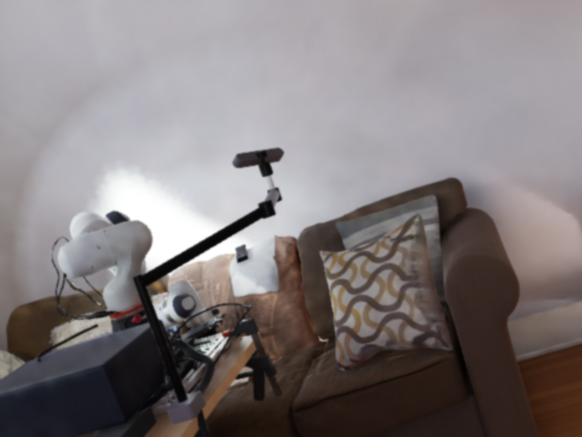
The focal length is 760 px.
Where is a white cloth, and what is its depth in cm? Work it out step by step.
Location: (261, 272)
Opposite edges: (230, 268), (275, 263)
Size in pixels = √((275 − 230)² + (268 − 263)²) = 45 px
Physical size ≈ 18.4 cm
Distance = focal length × physical size ÷ size in pixels = 760 × 18.4 ÷ 45 = 310.8 cm
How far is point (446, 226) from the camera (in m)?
2.89
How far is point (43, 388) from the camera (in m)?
1.67
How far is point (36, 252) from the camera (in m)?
3.29
